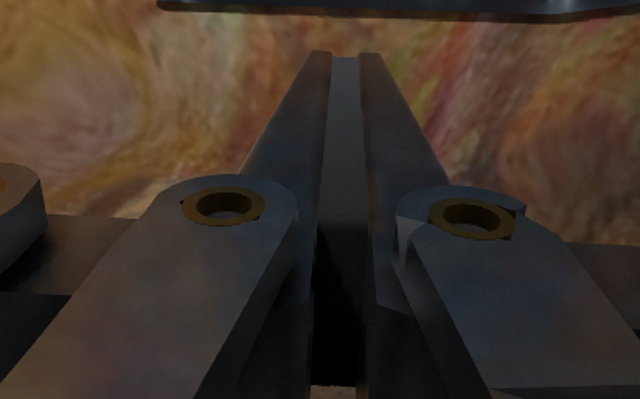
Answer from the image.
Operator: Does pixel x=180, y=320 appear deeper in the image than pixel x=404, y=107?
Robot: No.
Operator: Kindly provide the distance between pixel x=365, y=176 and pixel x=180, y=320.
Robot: Going straight from pixel x=365, y=176 to pixel x=180, y=320 covers 33 mm.
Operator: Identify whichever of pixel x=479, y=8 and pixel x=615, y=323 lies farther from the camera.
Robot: Between pixel x=479, y=8 and pixel x=615, y=323, the one lying at greater depth is pixel x=479, y=8.
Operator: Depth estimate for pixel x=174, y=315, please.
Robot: The image puts pixel x=174, y=315 at a depth of 30 mm.
